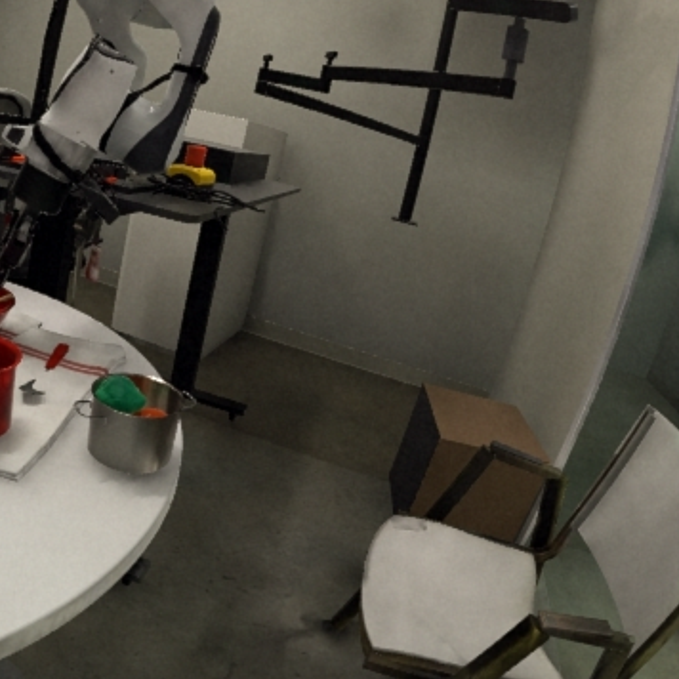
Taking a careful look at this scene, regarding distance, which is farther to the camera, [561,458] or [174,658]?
[561,458]

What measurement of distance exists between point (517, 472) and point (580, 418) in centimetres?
23.8

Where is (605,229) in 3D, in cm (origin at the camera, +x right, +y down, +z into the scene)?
(91.1, -34.6, 184.0)

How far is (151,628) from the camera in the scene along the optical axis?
1.15 metres

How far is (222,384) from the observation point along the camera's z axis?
246.8cm

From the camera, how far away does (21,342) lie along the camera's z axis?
69.7cm

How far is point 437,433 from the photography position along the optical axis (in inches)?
65.65

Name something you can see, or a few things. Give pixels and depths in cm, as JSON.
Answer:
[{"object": "white towel", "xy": [29, 433], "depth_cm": 51.9}, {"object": "small silver pot", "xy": [115, 441], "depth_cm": 51.7}, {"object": "white chair", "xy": [435, 590], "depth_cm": 99.4}]

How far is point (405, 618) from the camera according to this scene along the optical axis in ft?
2.91

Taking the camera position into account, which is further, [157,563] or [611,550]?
[157,563]

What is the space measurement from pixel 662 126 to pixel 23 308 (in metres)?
1.66

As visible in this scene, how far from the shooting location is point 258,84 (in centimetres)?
101.7

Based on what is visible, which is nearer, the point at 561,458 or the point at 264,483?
the point at 561,458

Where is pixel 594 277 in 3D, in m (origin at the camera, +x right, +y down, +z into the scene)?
(0.862, -0.189, 1.856)

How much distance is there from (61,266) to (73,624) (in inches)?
30.02

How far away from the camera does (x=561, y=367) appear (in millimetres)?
1964

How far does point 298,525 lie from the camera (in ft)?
5.55

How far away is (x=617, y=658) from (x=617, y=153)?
66.20 inches
